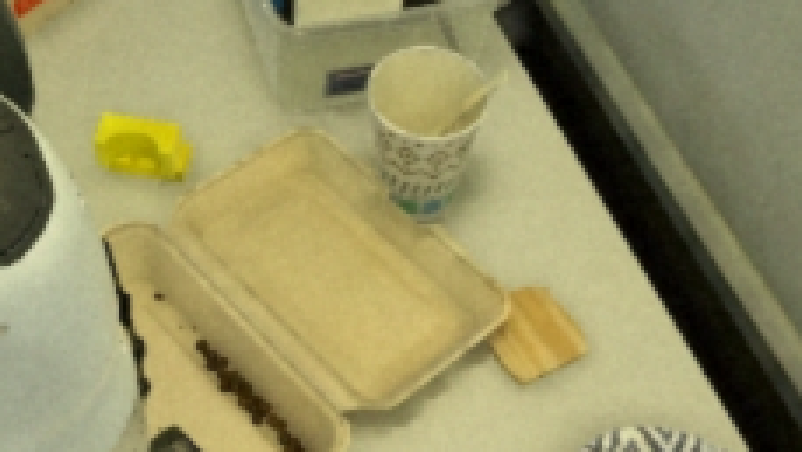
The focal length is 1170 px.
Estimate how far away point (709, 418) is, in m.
0.823
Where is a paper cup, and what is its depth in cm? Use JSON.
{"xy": [404, 113], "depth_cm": 89.5}
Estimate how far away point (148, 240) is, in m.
0.833
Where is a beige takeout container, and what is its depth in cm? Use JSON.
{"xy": [232, 261], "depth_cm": 86.2}
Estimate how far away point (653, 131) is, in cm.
98.0
